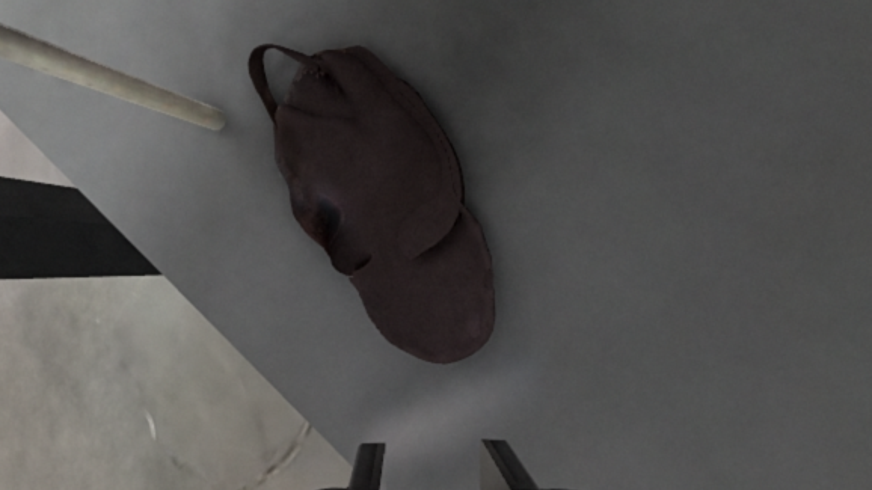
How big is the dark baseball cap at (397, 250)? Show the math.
Actual size ≈ 26.9 cm
Endpoints: (329, 49), (435, 363)
Size in the image = √((435 − 329)² + (363 − 49)²) = 331 px
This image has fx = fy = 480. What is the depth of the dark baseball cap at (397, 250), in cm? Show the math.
Depth = focal length × actual size / size in the image = 480 × 26.9 / 331 = 39.0 cm
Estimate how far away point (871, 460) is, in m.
0.292
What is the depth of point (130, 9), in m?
0.525
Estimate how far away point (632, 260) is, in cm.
34.2
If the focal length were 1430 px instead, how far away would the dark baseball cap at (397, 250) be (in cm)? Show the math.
Depth = focal length × actual size / size in the image = 1430 × 26.9 / 331 = 116.2 cm
